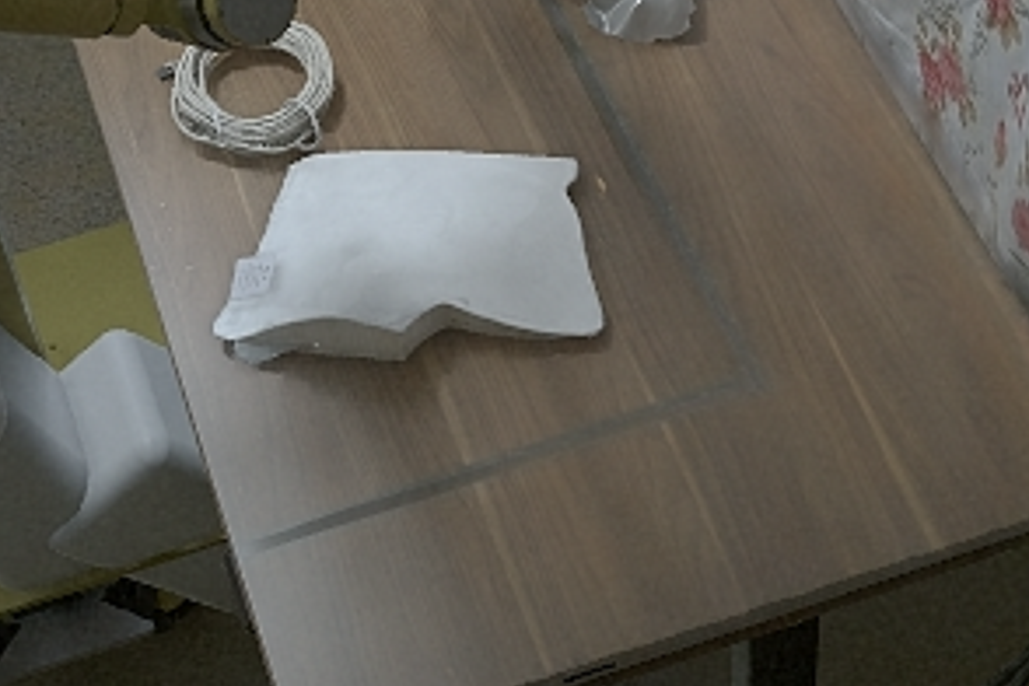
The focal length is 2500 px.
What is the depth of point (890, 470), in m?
2.155
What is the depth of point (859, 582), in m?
2.084
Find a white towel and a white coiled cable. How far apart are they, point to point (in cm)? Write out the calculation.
White towel: pixel (397, 253), depth ≈ 227.4 cm
White coiled cable: pixel (194, 92), depth ≈ 248.9 cm
Difference in the image plane ≈ 26.0 cm
Depth difference = 248.9 - 227.4 = 21.5 cm
Straight-line distance = √(difference in the image plane² + depth difference²) = √(26.0² + 21.5²) = 33.7 cm
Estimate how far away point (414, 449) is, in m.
2.200
